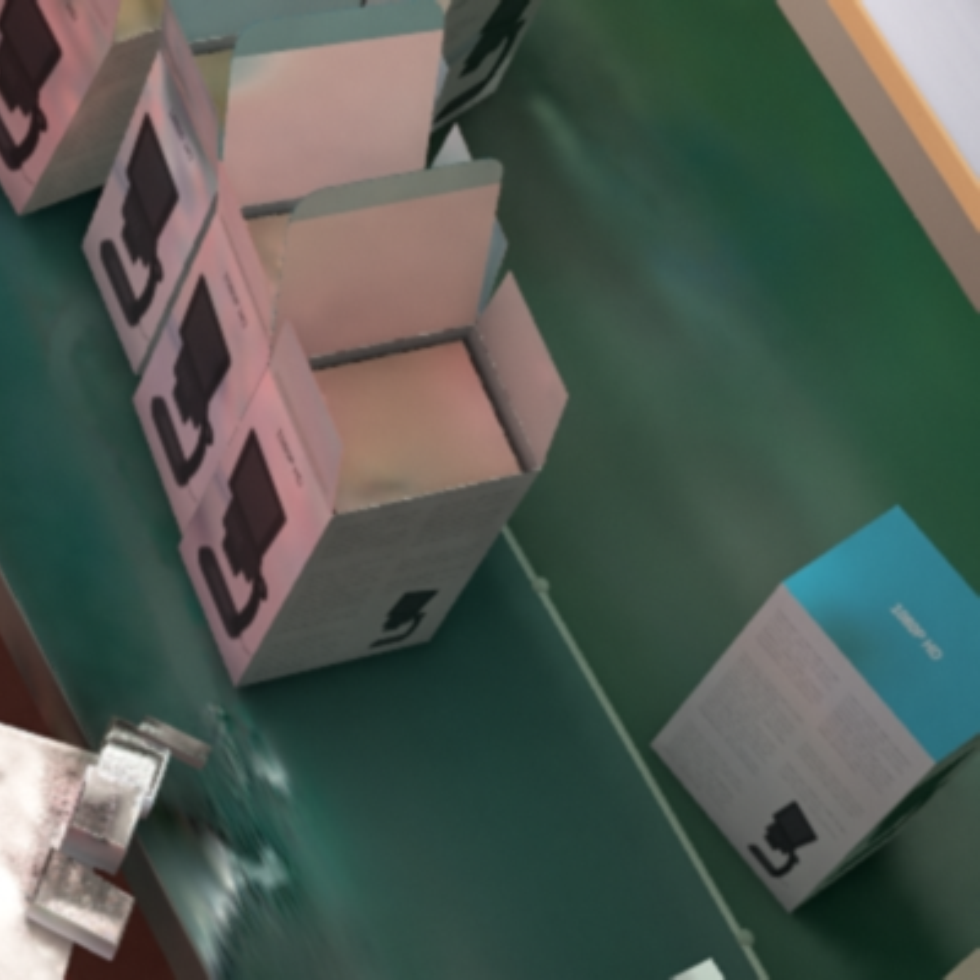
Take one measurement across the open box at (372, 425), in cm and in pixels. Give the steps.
Actual size ≈ 18.1 cm
Endpoints: (257, 387), (533, 480)
Size in pixels = √((533 - 257)² + (480 - 387)²) = 291 px
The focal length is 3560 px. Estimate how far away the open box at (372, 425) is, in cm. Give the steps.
Depth = focal length × actual size / size in pixels = 3560 × 18.1 / 291 = 221.4 cm
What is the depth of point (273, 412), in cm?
220.5
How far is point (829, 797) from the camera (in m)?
2.276
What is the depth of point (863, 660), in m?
2.198
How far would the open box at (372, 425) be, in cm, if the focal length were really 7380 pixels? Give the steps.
Depth = focal length × actual size / size in pixels = 7380 × 18.1 / 291 = 459.0 cm
